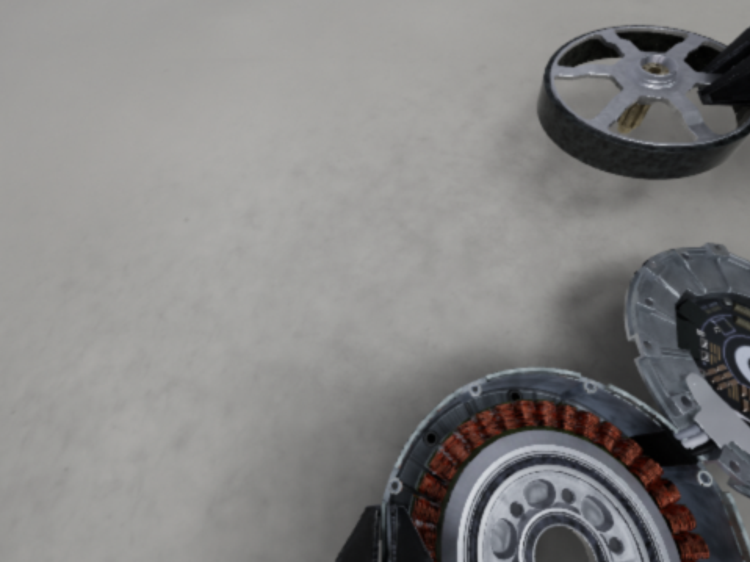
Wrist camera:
- From the end effector's own viewpoint, up or down to point at the silver spoked rotor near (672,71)?
- up
- how far ahead of the gripper tips is the silver spoked rotor along its axis
(Unit: cm) A rough figure will do. Spell it out.
- ten centimetres
- hmm, the silver spoked rotor... left of my hand or right?
- right
